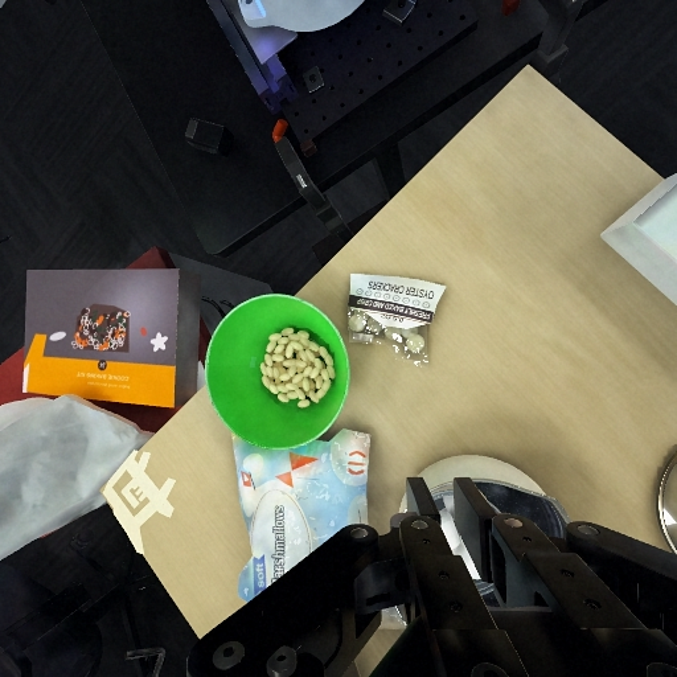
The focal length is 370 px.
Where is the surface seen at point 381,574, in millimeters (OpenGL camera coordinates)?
(12, -65, -102)

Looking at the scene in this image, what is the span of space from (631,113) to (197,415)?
1.340 meters

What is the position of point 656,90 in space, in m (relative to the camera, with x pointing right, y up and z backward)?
(0.865, 0.674, -1.005)

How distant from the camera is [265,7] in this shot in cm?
37.9

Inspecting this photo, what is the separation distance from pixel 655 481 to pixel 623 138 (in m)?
1.082

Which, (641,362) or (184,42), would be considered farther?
(184,42)

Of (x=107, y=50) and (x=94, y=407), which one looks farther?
(x=94, y=407)

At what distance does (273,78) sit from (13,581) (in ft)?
4.678

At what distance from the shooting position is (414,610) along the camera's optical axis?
86 mm

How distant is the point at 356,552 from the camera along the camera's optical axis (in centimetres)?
9.8

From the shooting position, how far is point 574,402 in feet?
1.207

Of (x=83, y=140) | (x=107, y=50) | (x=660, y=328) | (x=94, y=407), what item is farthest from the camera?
(x=83, y=140)

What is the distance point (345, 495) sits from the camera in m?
0.380

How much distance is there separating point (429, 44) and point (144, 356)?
620 mm

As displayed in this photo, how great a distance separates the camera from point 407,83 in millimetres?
426

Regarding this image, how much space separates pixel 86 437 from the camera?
2.041 ft

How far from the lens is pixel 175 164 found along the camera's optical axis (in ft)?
1.654
